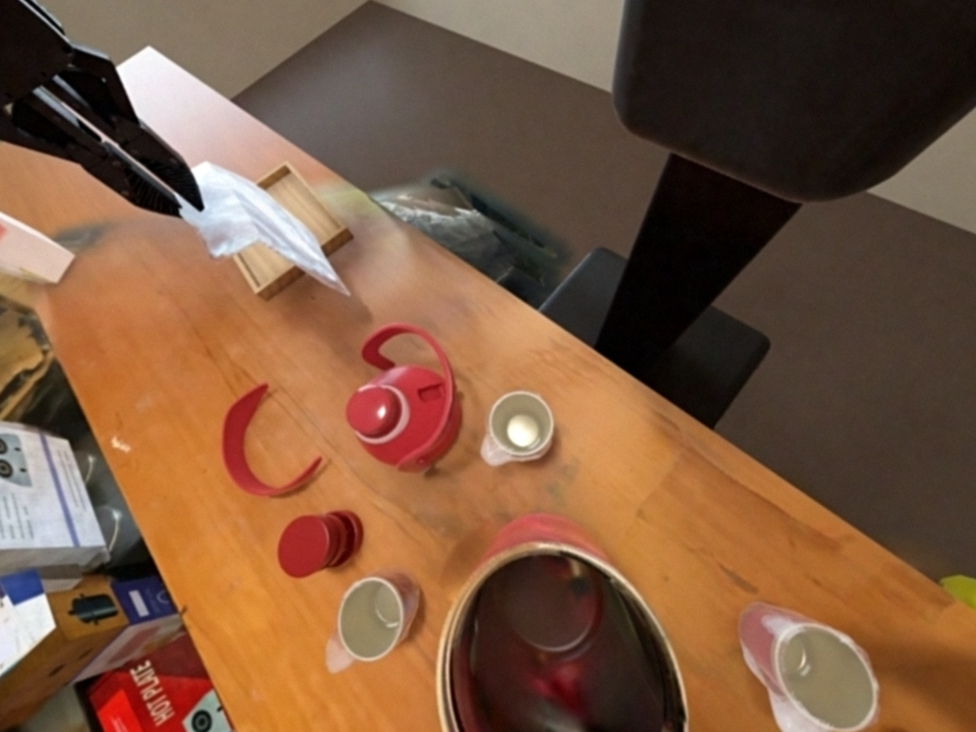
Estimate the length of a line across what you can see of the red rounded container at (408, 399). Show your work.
Physical size ~ 15.1 cm
Edges: (403, 472), (415, 326)
Size in pixels = sqrt((415 - 403)**2 + (472 - 326)**2) = 146 px
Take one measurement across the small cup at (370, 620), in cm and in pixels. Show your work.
Physical size ~ 7.1 cm
Edges: (337, 609), (407, 633)
Size in pixels = sqrt((407 - 337)**2 + (633 - 609)**2) = 74 px
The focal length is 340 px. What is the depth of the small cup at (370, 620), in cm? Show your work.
Depth = focal length * physical size / size in pixels = 340 * 7.1 / 74 = 32.6 cm
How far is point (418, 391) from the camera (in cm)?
41.2
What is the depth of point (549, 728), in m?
0.237
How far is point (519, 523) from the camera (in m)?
0.337
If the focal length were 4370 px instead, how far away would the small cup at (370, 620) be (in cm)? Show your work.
Depth = focal length * physical size / size in pixels = 4370 * 7.1 / 74 = 419.3 cm
